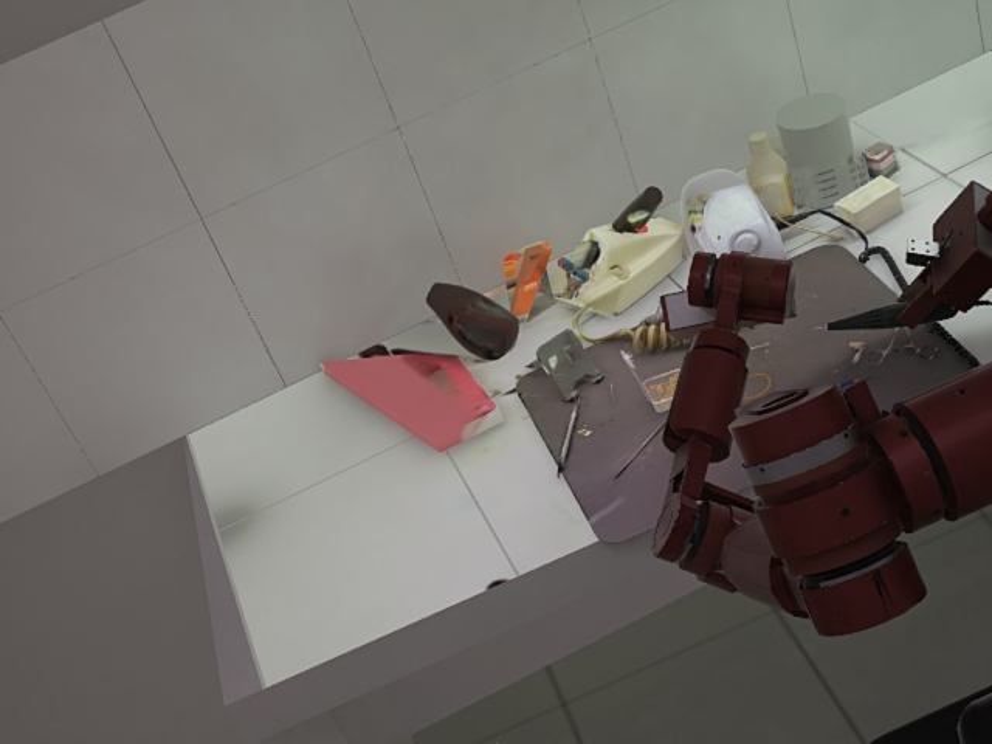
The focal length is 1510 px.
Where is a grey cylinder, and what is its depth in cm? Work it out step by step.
Position in the image: (831, 166)
Opposite edges: (807, 95), (830, 210)
Size in the image = sqrt((830 - 807)**2 + (210 - 95)**2) = 117 px
Real size ~ 16.5 cm
Depth = focal length * real size / size in the image = 1510 * 16.5 / 117 = 212.9 cm
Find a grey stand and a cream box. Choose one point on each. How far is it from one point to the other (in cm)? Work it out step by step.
Grey stand: pixel (566, 368), depth ~ 197.8 cm
Cream box: pixel (885, 206), depth ~ 206.0 cm
Offset in the image plane ~ 49.3 cm
Depth offset = 206.0 - 197.8 = 8.2 cm
Straight-line distance = sqrt(offset in the image plane**2 + depth offset**2) = sqrt(49.3**2 + 8.2**2) = 50.0 cm
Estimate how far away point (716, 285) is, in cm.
152.1
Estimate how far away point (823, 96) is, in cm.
211.3
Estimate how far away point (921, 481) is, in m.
1.043
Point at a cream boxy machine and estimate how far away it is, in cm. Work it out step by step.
Position in the image: (616, 273)
Opposite edges: (568, 302), (668, 220)
Size in the image = sqrt((668 - 568)**2 + (302 - 220)**2) = 129 px
Real size ~ 18.8 cm
Depth = focal length * real size / size in the image = 1510 * 18.8 / 129 = 220.1 cm
